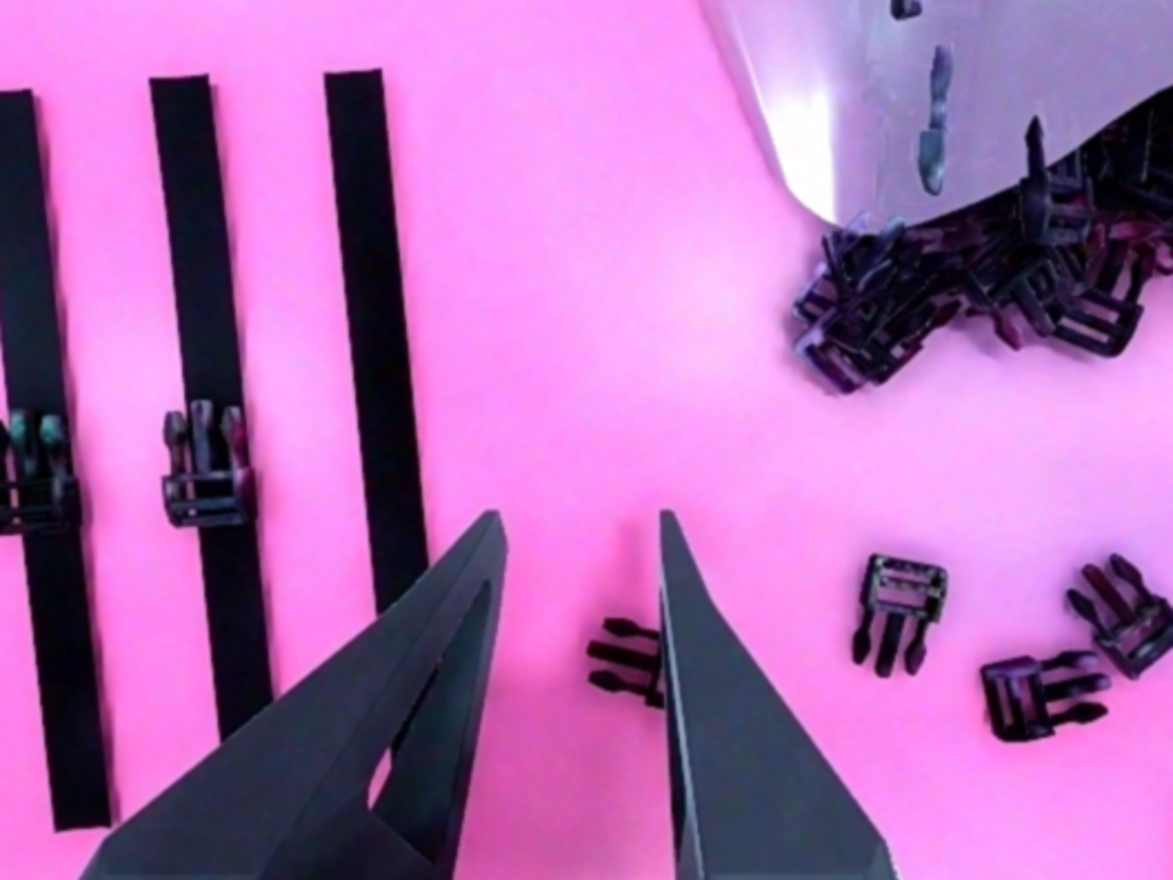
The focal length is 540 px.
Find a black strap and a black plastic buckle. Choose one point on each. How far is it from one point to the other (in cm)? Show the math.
Black strap: pixel (398, 476), depth ≈ 15.8 cm
Black plastic buckle: pixel (891, 643), depth ≈ 16.0 cm
Gap across the image ≈ 15.3 cm
Depth gap = 16.0 − 15.8 = 0.2 cm
Straight-line distance = √(gap across the image² + depth gap²) = √(15.3² + 0.2²) = 15.3 cm
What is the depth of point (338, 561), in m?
0.16
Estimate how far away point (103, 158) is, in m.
0.16
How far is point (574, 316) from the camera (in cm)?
16.0
